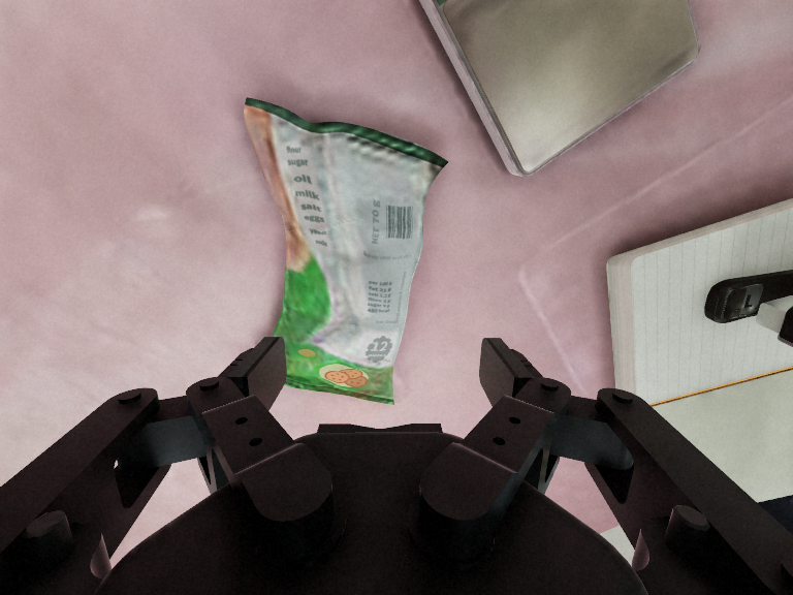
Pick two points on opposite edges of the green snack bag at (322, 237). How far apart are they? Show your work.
True size ≈ 18.7 cm
Endpoints: (290, 386), (348, 123)
Apparent size = √((348 − 290)² + (386 − 123)²) = 269 px
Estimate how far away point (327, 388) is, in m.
0.260
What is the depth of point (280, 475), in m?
0.055
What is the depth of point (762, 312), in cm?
20.5
